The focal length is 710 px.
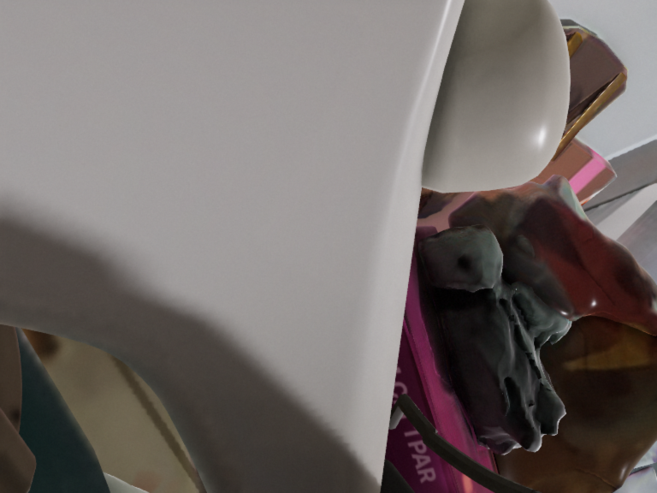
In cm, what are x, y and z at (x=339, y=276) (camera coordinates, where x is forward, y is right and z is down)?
(4.3, 0.1, 0.2)

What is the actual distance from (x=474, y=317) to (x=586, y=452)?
0.169m

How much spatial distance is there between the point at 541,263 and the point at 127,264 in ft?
1.643

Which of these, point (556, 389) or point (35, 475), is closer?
point (35, 475)

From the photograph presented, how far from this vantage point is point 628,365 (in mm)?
525

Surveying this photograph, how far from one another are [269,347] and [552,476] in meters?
0.582

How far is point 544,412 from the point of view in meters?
0.479

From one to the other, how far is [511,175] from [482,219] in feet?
1.630

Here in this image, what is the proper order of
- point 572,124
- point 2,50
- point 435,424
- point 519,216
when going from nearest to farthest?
point 2,50 → point 435,424 → point 519,216 → point 572,124

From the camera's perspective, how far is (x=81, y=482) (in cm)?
12.8

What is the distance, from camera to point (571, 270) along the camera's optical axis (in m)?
0.518

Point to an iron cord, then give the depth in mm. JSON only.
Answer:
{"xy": [504, 484], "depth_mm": 160}

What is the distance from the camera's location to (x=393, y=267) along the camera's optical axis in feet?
0.144

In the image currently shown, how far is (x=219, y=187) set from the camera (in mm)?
37

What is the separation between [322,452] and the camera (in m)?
0.055

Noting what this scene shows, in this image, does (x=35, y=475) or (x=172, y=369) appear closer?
(x=172, y=369)

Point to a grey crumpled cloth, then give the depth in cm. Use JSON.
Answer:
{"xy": [512, 324], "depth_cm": 49.4}

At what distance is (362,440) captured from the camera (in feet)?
0.183

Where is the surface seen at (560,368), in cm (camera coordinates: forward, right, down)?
(54.8, 17.9, 9.4)
